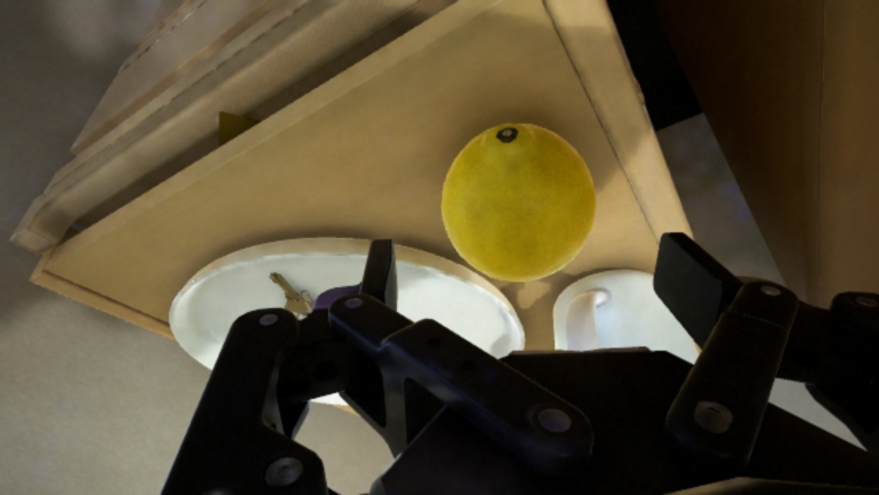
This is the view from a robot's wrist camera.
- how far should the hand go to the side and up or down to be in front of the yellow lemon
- Needs 1 mm to the left and 6 mm up to point at the yellow lemon.
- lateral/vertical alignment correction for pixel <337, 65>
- Roughly 78 mm to the left and 49 mm up.
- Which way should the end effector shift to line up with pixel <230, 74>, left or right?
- Left, judging by the image.
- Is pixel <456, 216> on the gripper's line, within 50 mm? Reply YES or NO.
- YES
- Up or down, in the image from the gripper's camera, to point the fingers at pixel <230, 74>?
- Up, as the camera sees it.
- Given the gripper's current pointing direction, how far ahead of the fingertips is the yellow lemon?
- Roughly 23 mm.
